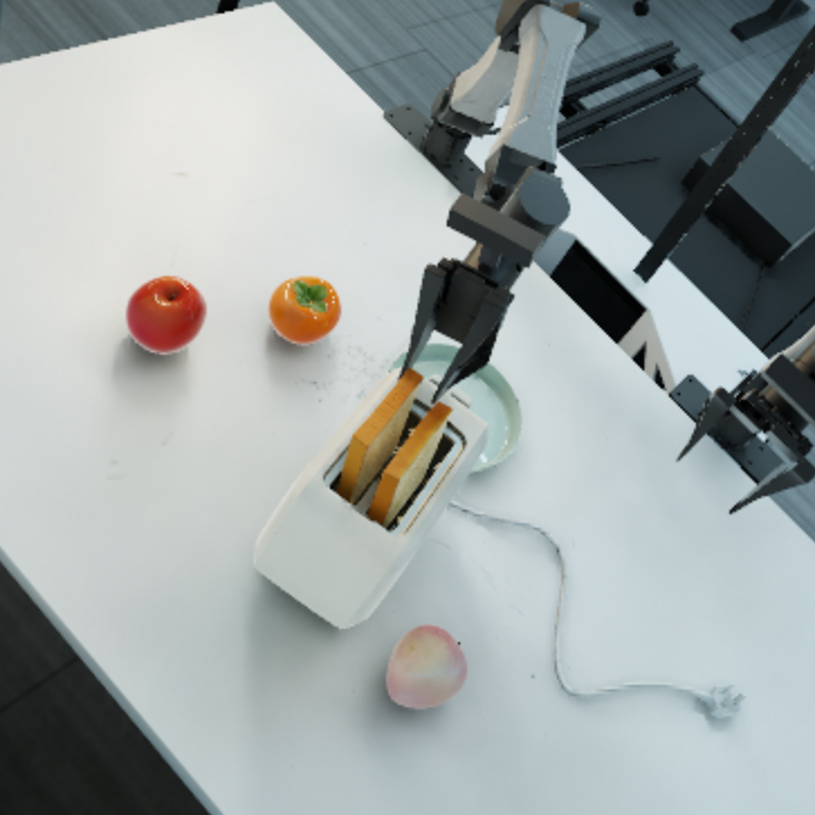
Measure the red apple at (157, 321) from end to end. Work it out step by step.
Real size ≈ 8.3 cm
Edges: (137, 342), (193, 285)
Size in pixels = √((193 − 137)² + (342 − 285)²) = 80 px
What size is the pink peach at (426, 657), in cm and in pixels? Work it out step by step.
Real size ≈ 7.6 cm
Edges: (426, 624), (426, 707)
Size in pixels = 707 − 624 = 83 px
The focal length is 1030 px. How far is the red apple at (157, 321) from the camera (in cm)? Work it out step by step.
Distance = focal length × real size / size in pixels = 1030 × 8.3 / 80 = 106.9 cm
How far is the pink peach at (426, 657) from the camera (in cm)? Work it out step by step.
Distance = focal length × real size / size in pixels = 1030 × 7.6 / 83 = 94.3 cm
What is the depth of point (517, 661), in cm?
110.2
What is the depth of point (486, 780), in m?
1.007
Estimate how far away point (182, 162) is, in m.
1.312
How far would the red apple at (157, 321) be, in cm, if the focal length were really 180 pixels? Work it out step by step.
Distance = focal length × real size / size in pixels = 180 × 8.3 / 80 = 18.7 cm
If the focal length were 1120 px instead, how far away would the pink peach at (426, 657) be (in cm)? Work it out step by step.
Distance = focal length × real size / size in pixels = 1120 × 7.6 / 83 = 102.6 cm
